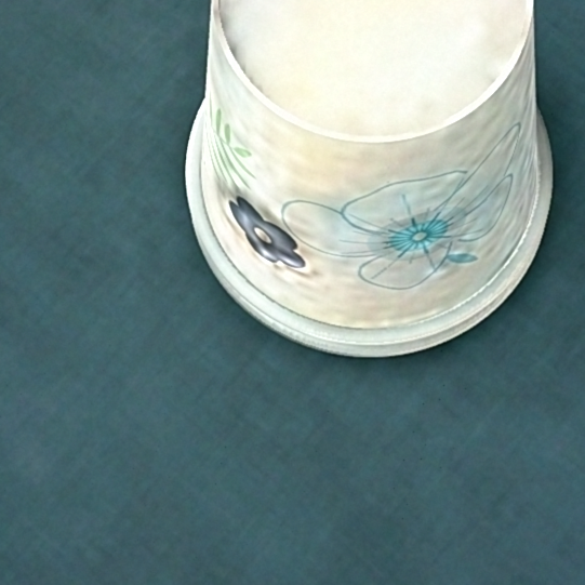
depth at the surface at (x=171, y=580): 16.1 in
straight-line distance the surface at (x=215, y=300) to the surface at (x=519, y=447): 2.7 in
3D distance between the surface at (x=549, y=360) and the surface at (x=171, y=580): 3.4 in
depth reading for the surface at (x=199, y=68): 17.4 in
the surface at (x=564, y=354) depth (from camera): 16.6 in
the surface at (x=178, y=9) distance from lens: 17.6 in
